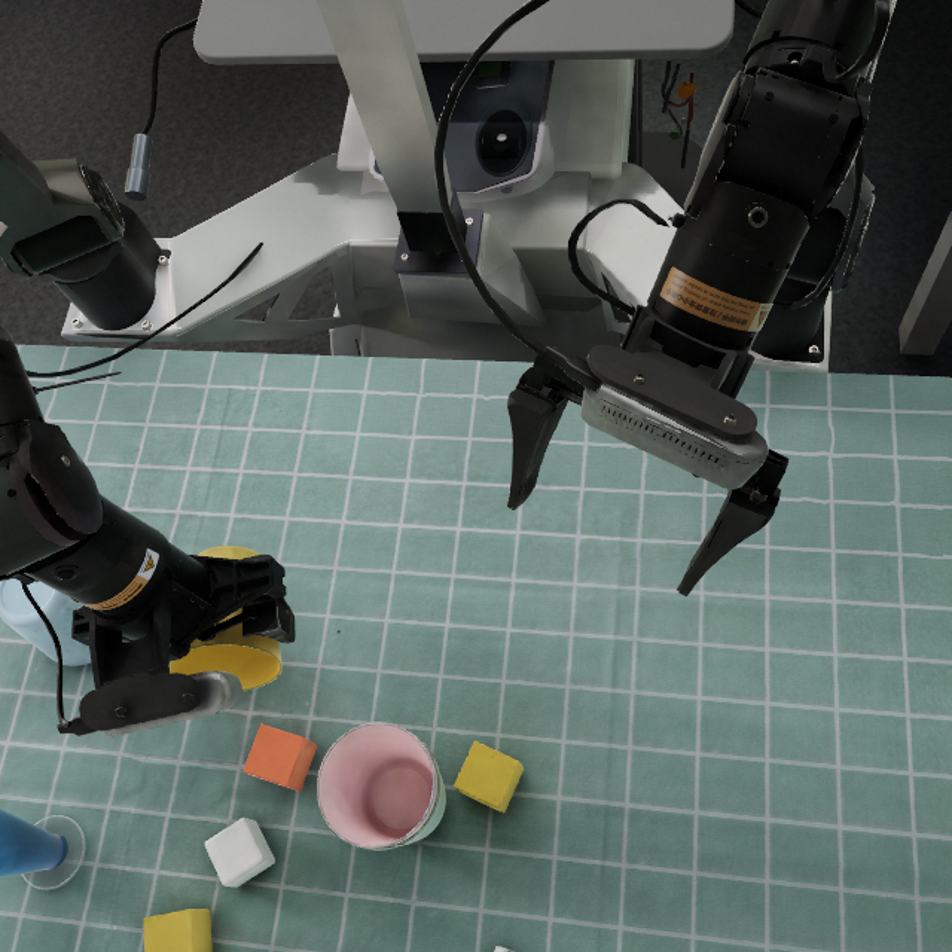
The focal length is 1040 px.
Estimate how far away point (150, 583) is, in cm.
59.9
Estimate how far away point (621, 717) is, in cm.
75.1
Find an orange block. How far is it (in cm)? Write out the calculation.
Location: (269, 745)
Edges: (251, 747), (309, 767)
Apparent span = sqrt((309 - 251)^2 + (767 - 747)^2) = 61 px
Actual span ≈ 4.6 cm
Depth = focal length * actual span / apparent span = 1040 * 4.6 / 61 = 78.4 cm
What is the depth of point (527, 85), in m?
1.024
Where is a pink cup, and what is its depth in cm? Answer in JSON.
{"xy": [369, 799], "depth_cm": 73.1}
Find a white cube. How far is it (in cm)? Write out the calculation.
Location: (243, 854)
Edges: (214, 865), (264, 840)
Apparent span = sqrt((264 - 214)^2 + (865 - 840)^2) = 56 px
Actual span ≈ 3.7 cm
Depth = focal length * actual span / apparent span = 1040 * 3.7 / 56 = 68.7 cm
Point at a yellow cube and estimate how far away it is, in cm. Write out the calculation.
Location: (479, 774)
Edges: (462, 764), (514, 788)
Apparent span = sqrt((514 - 462)^2 + (788 - 764)^2) = 57 px
Actual span ≈ 4.1 cm
Depth = focal length * actual span / apparent span = 1040 * 4.1 / 57 = 74.8 cm
